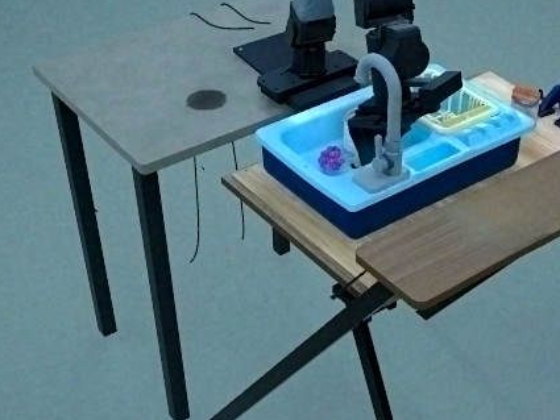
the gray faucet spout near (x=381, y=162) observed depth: 143cm
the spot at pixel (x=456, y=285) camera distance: 125cm
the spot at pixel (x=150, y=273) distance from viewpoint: 196cm
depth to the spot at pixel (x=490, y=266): 128cm
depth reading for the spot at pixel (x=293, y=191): 157cm
